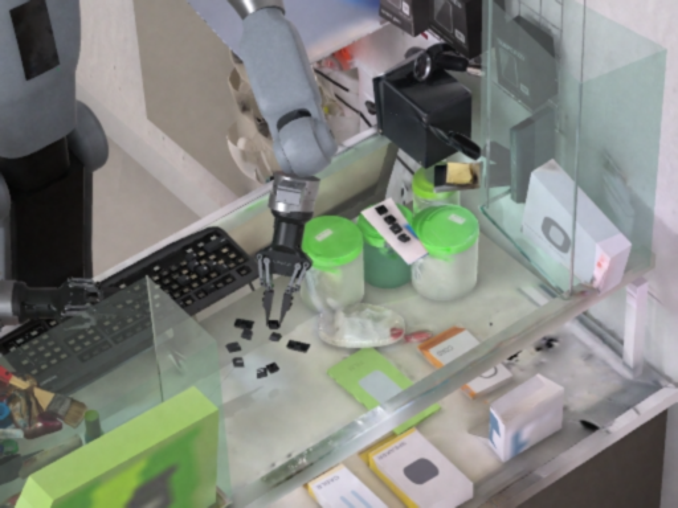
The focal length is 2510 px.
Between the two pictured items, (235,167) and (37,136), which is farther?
(235,167)

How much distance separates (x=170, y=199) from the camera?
5.847 m

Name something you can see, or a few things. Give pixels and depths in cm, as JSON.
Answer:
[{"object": "transparent glass panel", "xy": [581, 117], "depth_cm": 393.9}]

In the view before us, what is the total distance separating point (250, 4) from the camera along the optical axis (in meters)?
4.128

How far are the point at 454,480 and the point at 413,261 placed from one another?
0.382 meters

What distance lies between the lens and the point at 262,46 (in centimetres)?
409.6

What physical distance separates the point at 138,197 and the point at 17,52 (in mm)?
1564

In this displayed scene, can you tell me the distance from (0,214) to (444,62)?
0.845m

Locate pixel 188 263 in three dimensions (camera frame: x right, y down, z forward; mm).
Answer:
(-256, 17, 4284)

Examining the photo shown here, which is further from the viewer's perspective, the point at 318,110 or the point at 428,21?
the point at 428,21

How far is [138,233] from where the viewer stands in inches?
227.02

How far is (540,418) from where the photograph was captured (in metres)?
4.300

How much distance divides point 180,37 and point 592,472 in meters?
1.522

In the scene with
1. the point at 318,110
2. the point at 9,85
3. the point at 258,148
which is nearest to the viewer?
the point at 318,110

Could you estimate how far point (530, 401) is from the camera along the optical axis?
4268mm

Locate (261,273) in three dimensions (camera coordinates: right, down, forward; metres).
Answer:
(-0.126, 0.031, 4.084)

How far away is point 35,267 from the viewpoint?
4731 millimetres

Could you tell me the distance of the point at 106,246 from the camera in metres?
5.738
